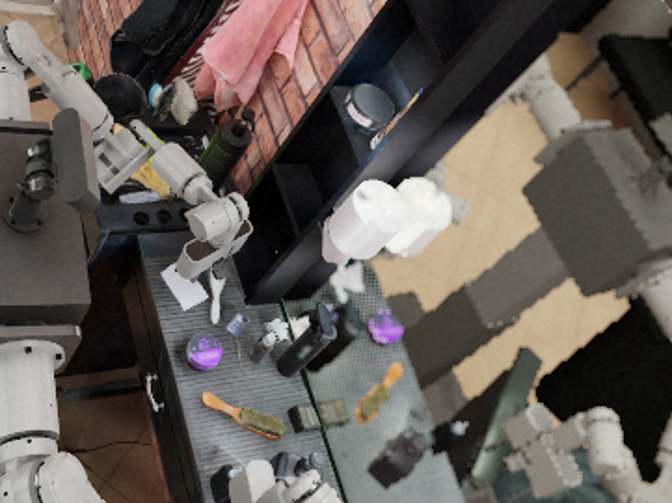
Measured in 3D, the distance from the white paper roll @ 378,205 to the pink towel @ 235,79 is 0.57 m.
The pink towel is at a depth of 2.11 m.
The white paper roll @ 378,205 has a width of 0.11 m.
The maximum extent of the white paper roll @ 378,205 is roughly 0.15 m.
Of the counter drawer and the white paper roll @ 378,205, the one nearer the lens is the white paper roll.
